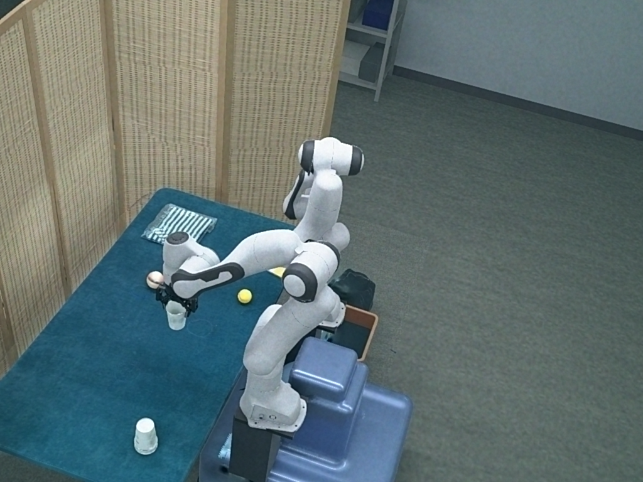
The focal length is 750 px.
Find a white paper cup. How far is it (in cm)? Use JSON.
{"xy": [147, 438], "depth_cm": 230.2}
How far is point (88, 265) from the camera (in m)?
3.467
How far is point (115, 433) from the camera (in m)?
2.382
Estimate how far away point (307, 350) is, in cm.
270.6
